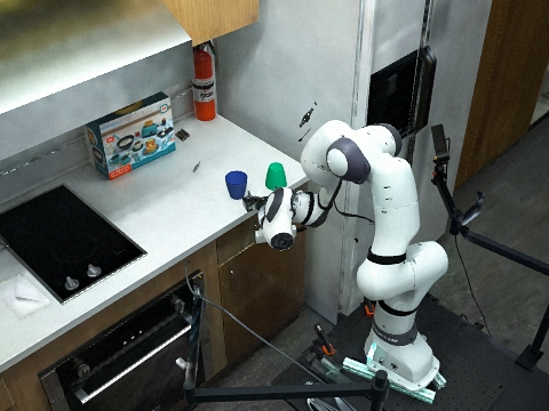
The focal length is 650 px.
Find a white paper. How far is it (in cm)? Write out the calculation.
Location: (24, 304)
Edges: (9, 308), (31, 285)
Apparent size = sqrt((31 - 9)^2 + (308 - 285)^2) = 32 px
Real size ≈ 9.0 cm
Distance = focal length * real size / apparent size = 650 * 9.0 / 32 = 182.8 cm
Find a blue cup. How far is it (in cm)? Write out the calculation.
Location: (238, 179)
Edges: (236, 170), (236, 199)
Apparent size = 199 - 170 = 29 px
Real size ≈ 10.4 cm
Distance = focal length * real size / apparent size = 650 * 10.4 / 29 = 233.1 cm
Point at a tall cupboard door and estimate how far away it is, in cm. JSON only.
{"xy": [516, 24], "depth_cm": 324.9}
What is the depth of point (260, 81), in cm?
250.2
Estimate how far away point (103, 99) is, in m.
1.614
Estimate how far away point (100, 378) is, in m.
2.050
